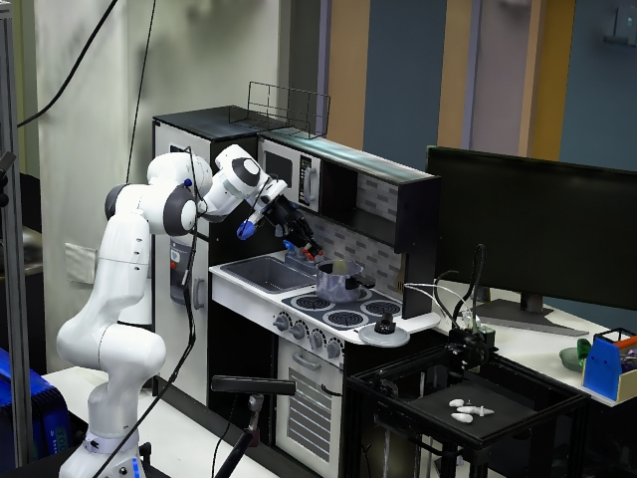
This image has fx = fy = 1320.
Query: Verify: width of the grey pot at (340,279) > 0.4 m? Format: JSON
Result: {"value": false}
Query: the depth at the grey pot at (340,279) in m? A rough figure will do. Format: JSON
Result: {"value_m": 3.5}
